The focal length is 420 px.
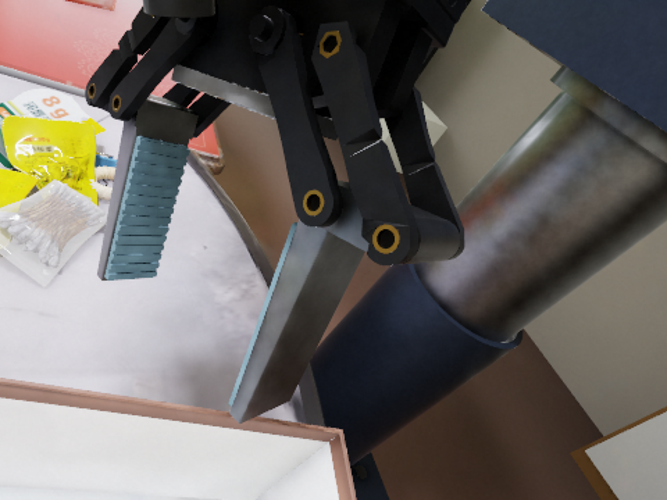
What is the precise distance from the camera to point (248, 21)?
0.376ft

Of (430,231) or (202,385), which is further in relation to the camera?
(202,385)

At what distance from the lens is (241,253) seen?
1.573 ft

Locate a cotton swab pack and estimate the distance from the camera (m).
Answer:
[39,247], 0.321 m

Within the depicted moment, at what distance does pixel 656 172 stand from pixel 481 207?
126 millimetres

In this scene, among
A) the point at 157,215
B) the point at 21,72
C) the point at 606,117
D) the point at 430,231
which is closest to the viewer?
the point at 430,231

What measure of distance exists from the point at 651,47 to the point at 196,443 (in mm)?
375

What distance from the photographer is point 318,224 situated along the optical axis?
3.80 inches

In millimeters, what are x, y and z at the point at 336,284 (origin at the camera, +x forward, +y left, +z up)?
(120, -1, -10)

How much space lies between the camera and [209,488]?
0.266 metres

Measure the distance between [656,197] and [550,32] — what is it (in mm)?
151

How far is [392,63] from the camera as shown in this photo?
111 mm

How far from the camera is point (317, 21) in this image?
4.00 inches

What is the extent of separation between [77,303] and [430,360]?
0.340m

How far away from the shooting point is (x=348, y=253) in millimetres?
115

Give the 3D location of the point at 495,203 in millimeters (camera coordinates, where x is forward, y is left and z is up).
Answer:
(394, -145, 42)

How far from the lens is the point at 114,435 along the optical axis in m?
0.201

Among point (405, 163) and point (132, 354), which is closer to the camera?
point (405, 163)
